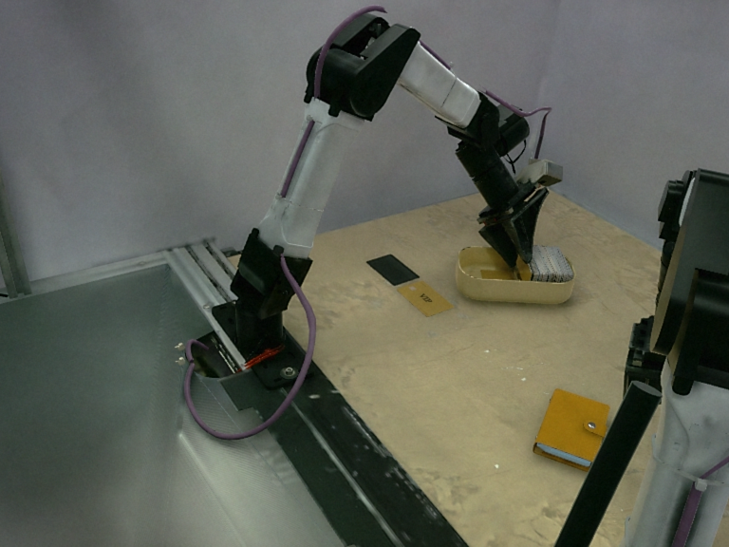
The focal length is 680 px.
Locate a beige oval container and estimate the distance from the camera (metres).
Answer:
(507, 290), 1.051 metres

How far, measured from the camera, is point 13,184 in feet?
3.204

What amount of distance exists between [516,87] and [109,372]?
958 millimetres

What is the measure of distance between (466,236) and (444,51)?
1.130 ft

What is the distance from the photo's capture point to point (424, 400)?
0.879 meters

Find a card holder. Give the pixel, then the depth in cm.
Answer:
(578, 436), 80.4 cm

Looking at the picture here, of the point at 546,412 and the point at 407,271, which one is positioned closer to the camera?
the point at 546,412

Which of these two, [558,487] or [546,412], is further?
[546,412]

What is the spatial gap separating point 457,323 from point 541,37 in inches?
26.86

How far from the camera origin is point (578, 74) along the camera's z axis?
4.413ft

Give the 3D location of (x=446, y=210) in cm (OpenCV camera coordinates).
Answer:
(16.2, -12.4, 132.9)

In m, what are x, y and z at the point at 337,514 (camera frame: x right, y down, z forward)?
(-0.028, 0.253, 0.719)

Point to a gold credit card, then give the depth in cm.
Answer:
[439, 304], 105.7 cm

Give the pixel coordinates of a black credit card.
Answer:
(401, 272)

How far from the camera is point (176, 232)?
3.751 ft

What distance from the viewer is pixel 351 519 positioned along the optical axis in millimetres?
713

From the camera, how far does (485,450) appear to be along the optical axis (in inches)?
31.87

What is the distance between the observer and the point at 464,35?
125.4cm

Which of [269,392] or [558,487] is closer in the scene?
[558,487]

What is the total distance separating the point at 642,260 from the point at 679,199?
0.609 m

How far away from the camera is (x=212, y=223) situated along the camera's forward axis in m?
1.171
